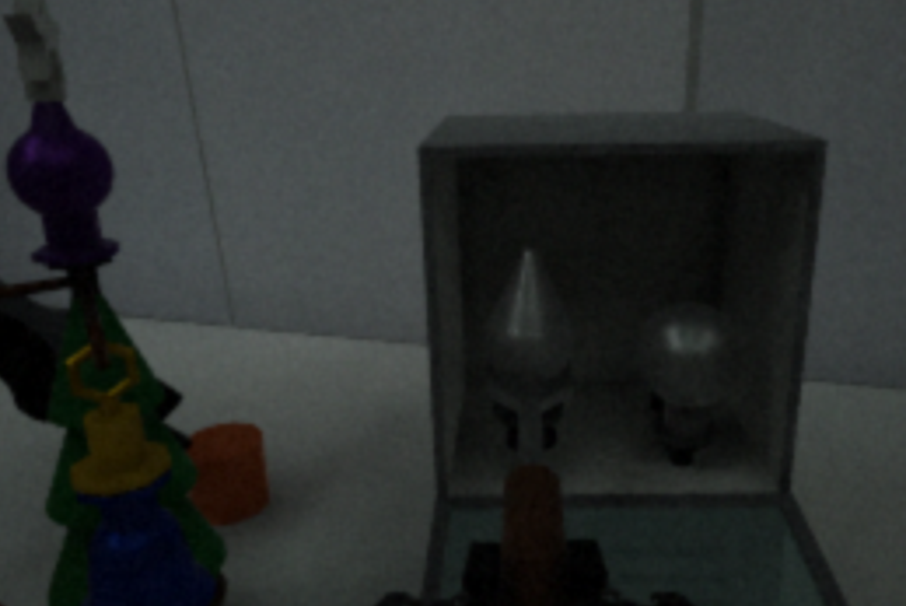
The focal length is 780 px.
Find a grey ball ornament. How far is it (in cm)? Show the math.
Position in the image: (708, 362)
Opposite edges: (690, 301), (690, 447)
Apparent span = 447 - 301 = 146 px
True span ≈ 5.7 cm
Depth = focal length × true span / apparent span = 780 × 5.7 / 146 = 30.5 cm
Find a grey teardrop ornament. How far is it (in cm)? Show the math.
Position in the image: (522, 310)
Opposite edges: (508, 378), (555, 287)
Apparent span = √((555 - 508)² + (378 - 287)²) = 102 px
True span ≈ 3.6 cm
Depth = focal length × true span / apparent span = 780 × 3.6 / 102 = 27.5 cm
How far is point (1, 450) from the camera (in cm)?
50.4
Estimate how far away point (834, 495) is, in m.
0.440
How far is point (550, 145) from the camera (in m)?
0.252
